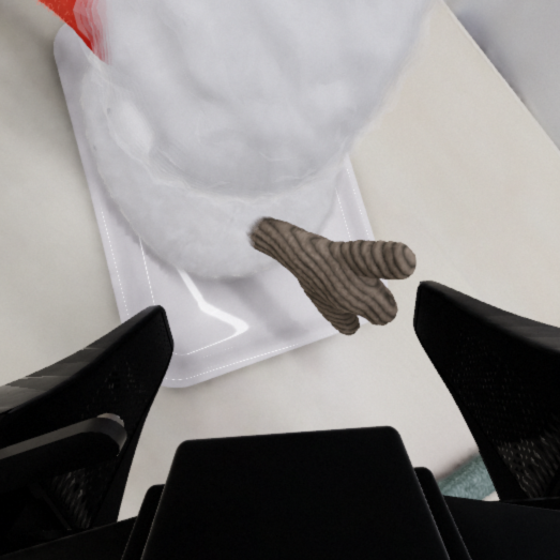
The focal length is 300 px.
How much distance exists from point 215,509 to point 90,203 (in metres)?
0.230

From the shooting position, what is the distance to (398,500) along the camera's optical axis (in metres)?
0.024

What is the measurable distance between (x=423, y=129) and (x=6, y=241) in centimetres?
35.8

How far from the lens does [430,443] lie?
25.9cm

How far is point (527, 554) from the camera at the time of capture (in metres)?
0.032

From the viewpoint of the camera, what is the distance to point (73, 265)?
0.652ft

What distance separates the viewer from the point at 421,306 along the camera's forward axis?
0.383 feet

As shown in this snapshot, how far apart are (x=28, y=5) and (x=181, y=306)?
235 mm

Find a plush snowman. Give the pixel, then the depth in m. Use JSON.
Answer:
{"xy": [198, 102], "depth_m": 0.065}

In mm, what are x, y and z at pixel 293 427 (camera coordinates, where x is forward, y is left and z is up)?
(227, -11, -109)

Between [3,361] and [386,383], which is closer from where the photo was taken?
[3,361]

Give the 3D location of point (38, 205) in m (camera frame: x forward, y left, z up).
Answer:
(0.197, 0.156, 0.049)

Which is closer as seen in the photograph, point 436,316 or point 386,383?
point 436,316

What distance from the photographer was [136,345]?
102 mm

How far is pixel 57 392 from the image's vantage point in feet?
0.221

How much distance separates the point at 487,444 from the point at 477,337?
0.095ft

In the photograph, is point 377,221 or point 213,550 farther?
point 377,221

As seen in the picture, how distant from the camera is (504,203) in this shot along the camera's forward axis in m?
0.324
